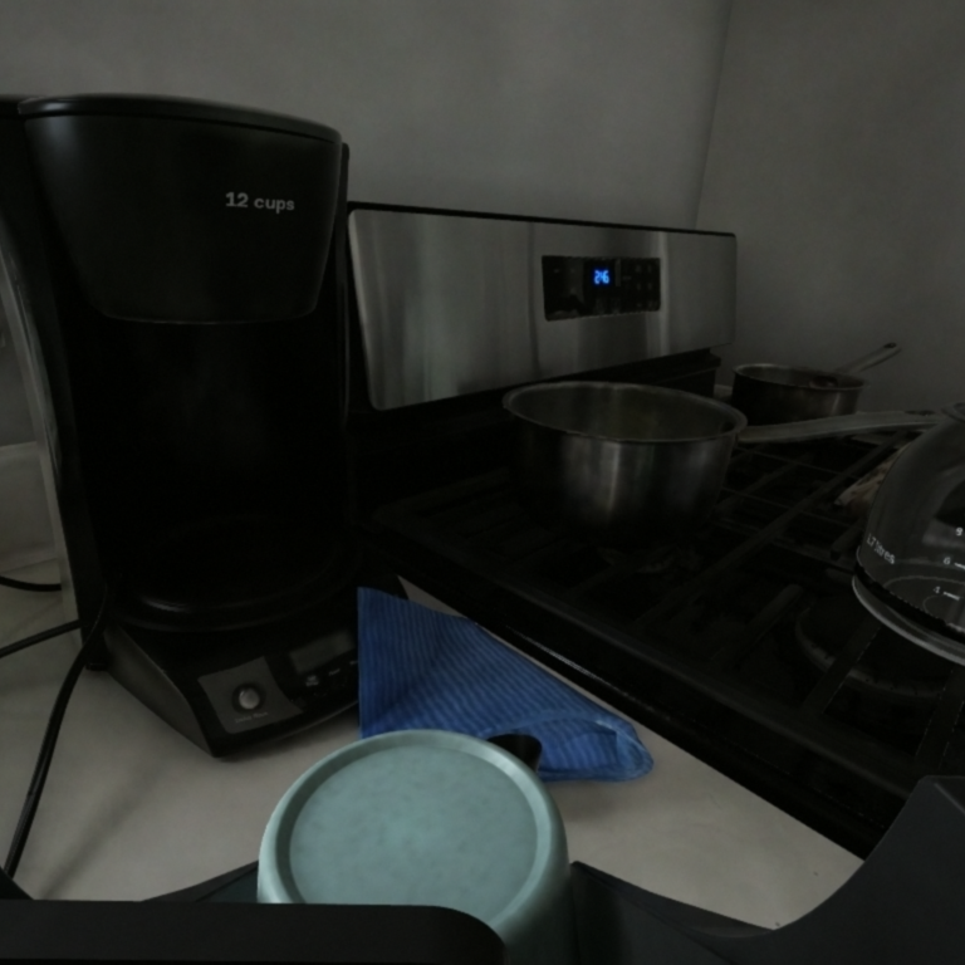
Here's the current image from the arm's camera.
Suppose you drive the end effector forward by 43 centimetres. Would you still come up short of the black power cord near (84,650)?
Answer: No.
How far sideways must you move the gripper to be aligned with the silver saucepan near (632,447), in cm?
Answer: right by 13.8
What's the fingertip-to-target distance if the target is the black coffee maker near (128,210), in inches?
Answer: 11.3
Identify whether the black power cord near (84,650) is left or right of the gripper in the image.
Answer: left
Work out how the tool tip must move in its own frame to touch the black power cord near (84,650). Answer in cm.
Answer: left by 18.3, then down by 6.1, then forward by 18.6
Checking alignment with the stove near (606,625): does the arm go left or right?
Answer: right
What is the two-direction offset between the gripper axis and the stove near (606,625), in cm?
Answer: right by 10.8, then down by 8.2
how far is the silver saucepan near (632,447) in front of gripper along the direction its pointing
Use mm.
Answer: 315
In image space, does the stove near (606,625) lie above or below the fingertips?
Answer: Above.
